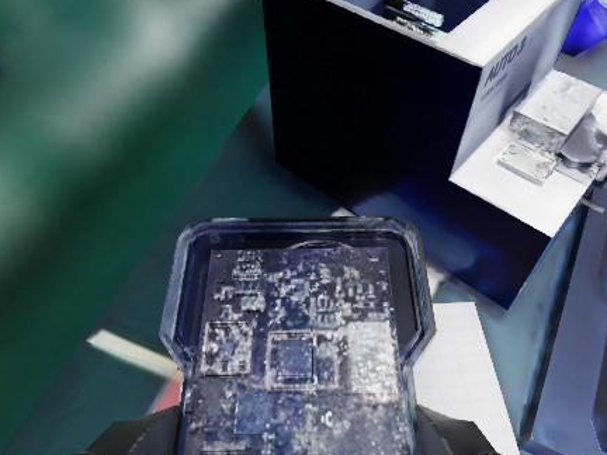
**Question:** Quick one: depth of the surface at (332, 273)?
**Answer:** Roughly 21.4 centimetres from the viewpoint.

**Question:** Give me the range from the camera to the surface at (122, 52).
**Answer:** 45.7 centimetres from the camera.

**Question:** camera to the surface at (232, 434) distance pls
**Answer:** The depth is 17.7 centimetres.

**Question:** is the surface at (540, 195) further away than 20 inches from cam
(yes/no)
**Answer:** No.

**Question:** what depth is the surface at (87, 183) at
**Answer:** Maybe 36.5 centimetres.

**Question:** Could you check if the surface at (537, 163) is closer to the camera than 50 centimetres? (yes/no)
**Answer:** Yes.

